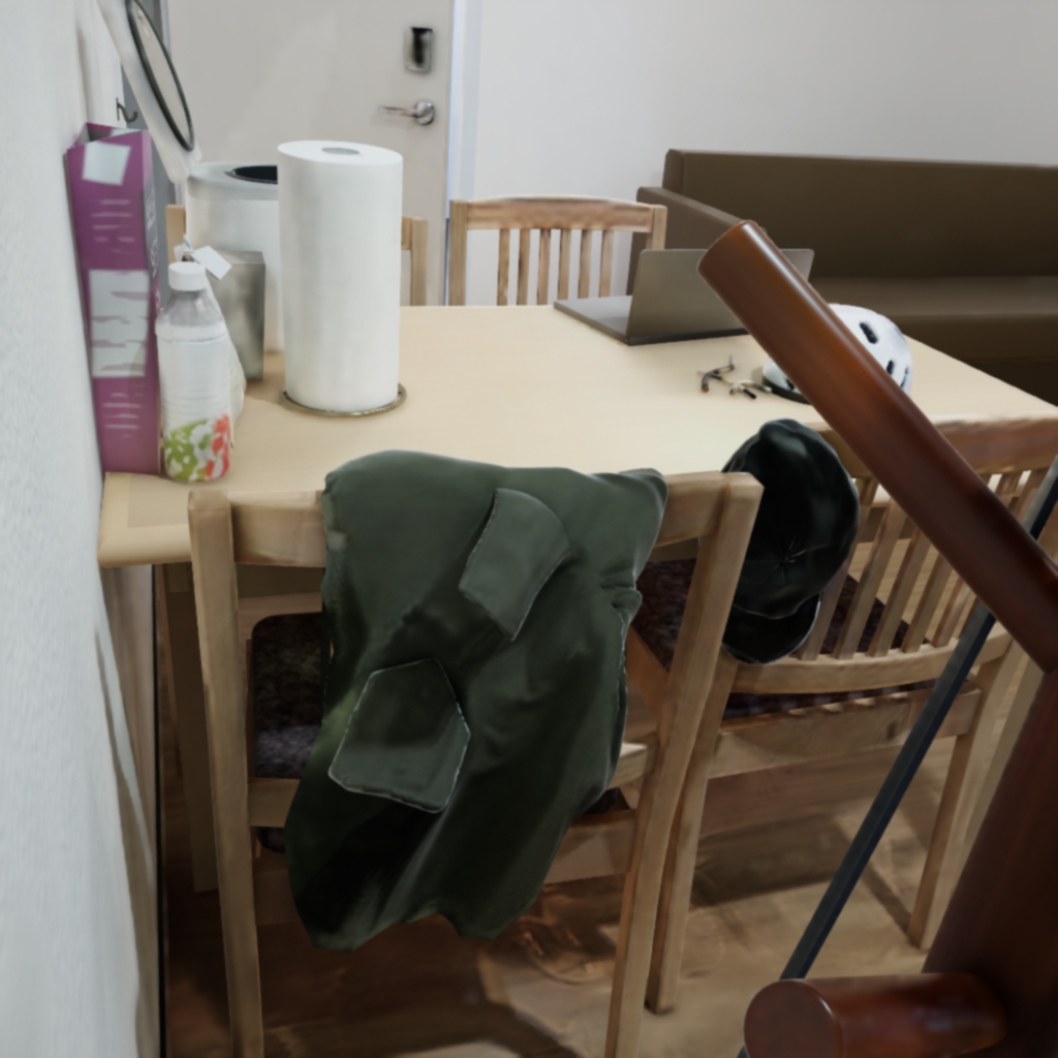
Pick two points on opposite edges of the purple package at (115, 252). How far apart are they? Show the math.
True size ~ 37.4 cm
Opposite edges: (107, 126), (131, 473)
Size in the image = sqrt((131 - 107)**2 + (473 - 126)**2) = 348 px
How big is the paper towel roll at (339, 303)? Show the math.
True size ~ 31.7 cm
Opposite edges: (339, 141), (339, 412)
Size in the image = 412 - 141 = 271 px
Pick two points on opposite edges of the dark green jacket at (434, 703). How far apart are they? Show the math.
True size ~ 24.2 cm
Opposite edges: (320, 691), (625, 724)
Size in the image = sqrt((625 - 320)**2 + (724 - 691)**2) = 307 px
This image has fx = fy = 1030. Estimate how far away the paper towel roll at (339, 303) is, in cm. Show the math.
Distance from the camera = focal length * true size / size in the image = 1030 * 31.7 / 271 = 120.5 cm
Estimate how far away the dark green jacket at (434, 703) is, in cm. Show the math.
Distance from the camera = focal length * true size / size in the image = 1030 * 24.2 / 307 = 81.2 cm
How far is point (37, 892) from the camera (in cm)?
46.9
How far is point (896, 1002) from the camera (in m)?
0.20
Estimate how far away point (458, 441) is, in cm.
118.1
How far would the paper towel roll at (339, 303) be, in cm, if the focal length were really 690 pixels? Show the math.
Distance from the camera = focal length * true size / size in the image = 690 * 31.7 / 271 = 80.7 cm
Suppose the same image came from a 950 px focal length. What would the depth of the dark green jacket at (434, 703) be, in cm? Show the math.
Distance from the camera = focal length * true size / size in the image = 950 * 24.2 / 307 = 74.9 cm
